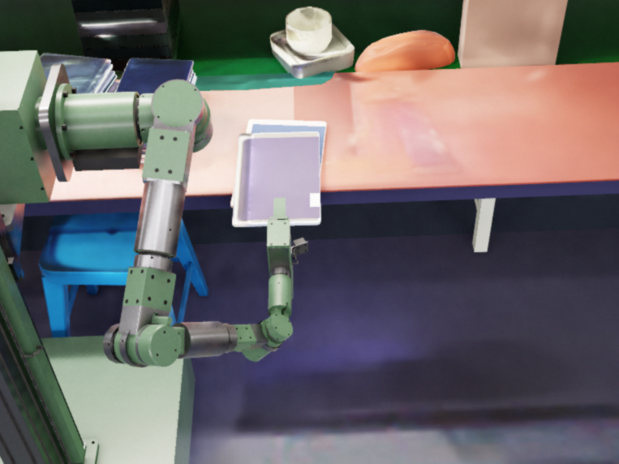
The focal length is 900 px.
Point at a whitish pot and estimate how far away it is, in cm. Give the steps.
Position in the image: (320, 40)
Endpoints: (287, 14), (329, 71)
Size in pixels = sqrt((329 - 287)**2 + (71 - 14)**2) = 71 px
Physical size ~ 17.8 cm
Depth = focal length * physical size / size in pixels = 900 * 17.8 / 71 = 225.6 cm
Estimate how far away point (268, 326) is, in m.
1.63
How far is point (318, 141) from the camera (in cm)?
202.1
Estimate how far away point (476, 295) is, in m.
2.61
